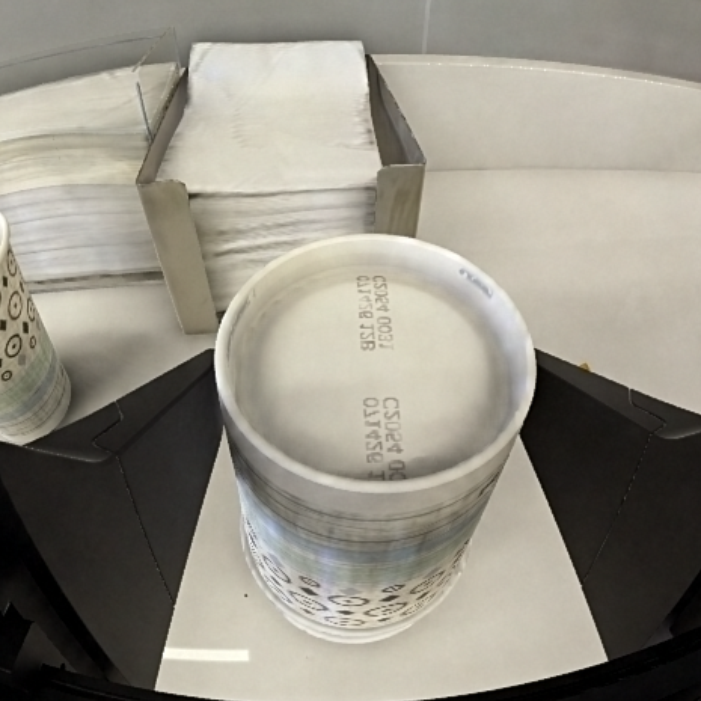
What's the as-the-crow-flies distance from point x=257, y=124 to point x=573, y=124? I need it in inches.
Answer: Around 11.7 inches, point to point.
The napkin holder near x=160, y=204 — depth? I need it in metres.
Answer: 0.210 metres, roughly.
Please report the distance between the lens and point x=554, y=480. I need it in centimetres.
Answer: Point x=554, y=480 sits about 9.0 centimetres away.
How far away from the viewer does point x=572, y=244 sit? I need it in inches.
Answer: Depth: 13.7 inches.
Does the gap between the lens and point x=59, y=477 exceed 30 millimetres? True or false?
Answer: true
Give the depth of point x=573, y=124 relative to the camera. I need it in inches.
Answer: About 14.9 inches.
